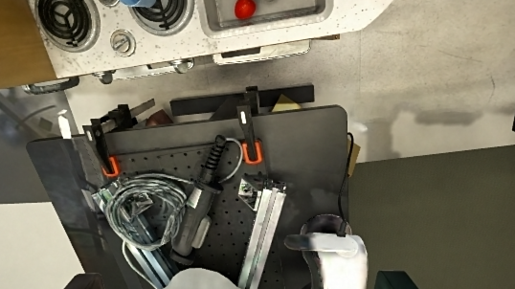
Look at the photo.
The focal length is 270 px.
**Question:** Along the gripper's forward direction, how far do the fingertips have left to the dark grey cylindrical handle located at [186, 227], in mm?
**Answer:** The dark grey cylindrical handle located at [186, 227] is 345 millimeters ahead.

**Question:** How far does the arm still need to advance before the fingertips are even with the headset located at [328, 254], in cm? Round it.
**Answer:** About 24 centimeters.

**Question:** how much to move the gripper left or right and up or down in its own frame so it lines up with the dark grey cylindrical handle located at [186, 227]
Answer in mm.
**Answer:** The in-plane displacement from the gripper axis to the dark grey cylindrical handle located at [186, 227] amounts to 112 millimeters to the left and 206 millimeters down.

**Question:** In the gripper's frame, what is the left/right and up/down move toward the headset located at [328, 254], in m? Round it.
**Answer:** The in-plane displacement from the gripper axis to the headset located at [328, 254] amounts to 0.11 meters to the right and 0.18 meters down.

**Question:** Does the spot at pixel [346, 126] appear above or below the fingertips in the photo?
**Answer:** In the photo, the spot at pixel [346, 126] is above the fingertips.

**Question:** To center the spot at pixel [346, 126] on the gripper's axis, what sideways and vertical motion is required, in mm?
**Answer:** The in-plane displacement from the gripper axis to the spot at pixel [346, 126] amounts to 158 millimeters to the right and 24 millimeters down.

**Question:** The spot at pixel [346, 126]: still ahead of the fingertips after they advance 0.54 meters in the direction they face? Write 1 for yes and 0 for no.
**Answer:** 0

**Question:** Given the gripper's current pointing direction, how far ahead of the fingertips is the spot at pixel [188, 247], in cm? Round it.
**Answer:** Around 35 centimeters to go.

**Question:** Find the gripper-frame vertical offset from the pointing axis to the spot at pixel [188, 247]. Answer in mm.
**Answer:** The TCP, moving up or down in the gripper's frame to center on the spot at pixel [188, 247], needs to go 250 millimeters down.

